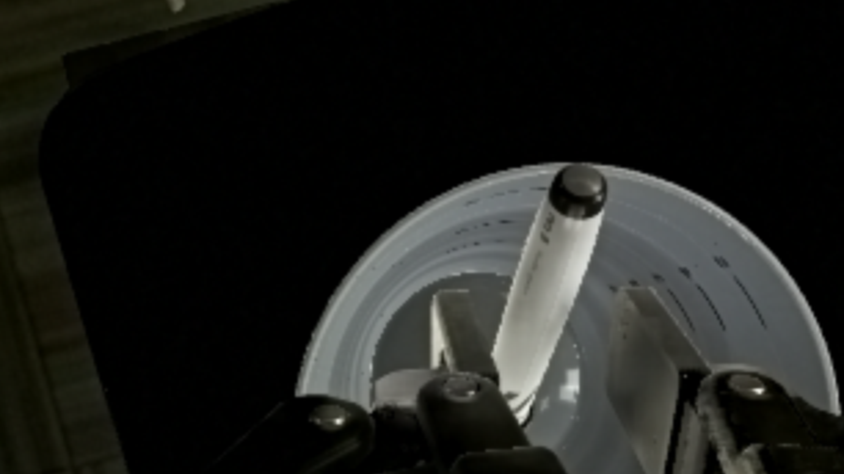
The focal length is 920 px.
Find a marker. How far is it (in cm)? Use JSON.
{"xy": [575, 191], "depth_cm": 14.1}
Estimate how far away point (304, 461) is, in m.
0.11
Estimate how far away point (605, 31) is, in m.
0.26
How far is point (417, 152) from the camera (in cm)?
26.5
